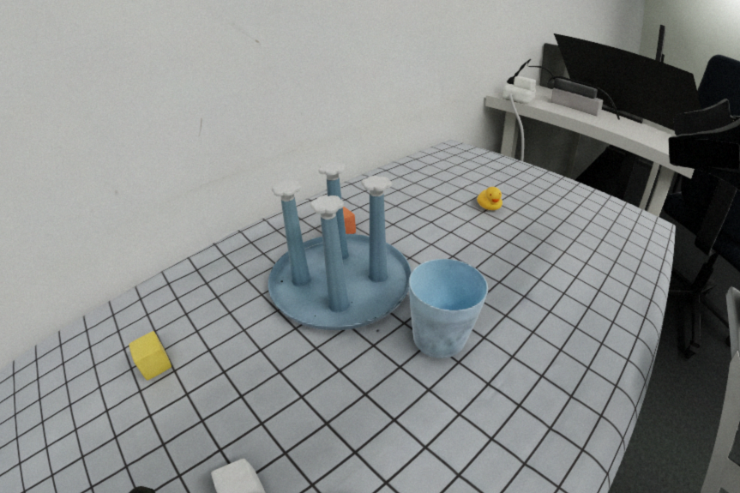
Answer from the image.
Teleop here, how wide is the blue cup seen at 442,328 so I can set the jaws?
about 6.7cm
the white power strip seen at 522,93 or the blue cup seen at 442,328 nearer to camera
the blue cup
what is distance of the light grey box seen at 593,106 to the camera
about 81.1cm
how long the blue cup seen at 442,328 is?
about 10.0cm
